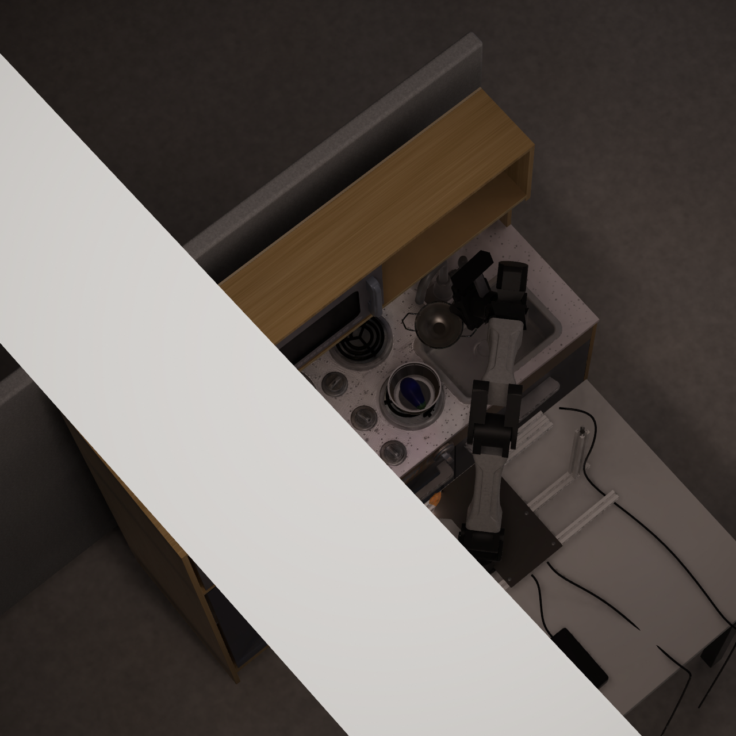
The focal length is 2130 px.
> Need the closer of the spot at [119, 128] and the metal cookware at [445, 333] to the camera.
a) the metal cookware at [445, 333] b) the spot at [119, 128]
a
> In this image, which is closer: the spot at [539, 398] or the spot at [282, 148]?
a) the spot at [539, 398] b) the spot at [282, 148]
a
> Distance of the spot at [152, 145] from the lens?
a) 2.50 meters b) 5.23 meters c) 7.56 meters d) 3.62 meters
b
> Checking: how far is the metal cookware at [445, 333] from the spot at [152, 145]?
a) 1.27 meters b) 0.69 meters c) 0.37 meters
a
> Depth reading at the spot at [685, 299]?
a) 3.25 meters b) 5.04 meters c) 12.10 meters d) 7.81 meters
b
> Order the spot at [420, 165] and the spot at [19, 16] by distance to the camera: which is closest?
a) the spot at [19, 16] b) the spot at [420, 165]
b
